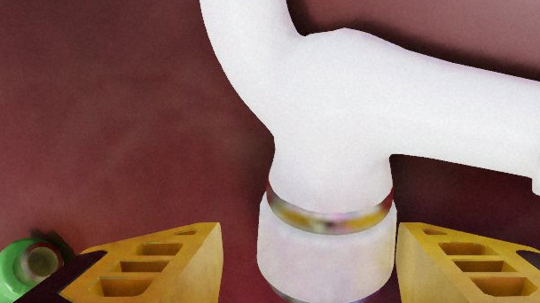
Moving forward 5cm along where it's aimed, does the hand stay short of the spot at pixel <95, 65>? yes
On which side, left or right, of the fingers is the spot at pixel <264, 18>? left
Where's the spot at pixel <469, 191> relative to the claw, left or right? right
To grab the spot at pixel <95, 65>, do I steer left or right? left
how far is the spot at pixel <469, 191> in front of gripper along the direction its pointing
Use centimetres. 0.7
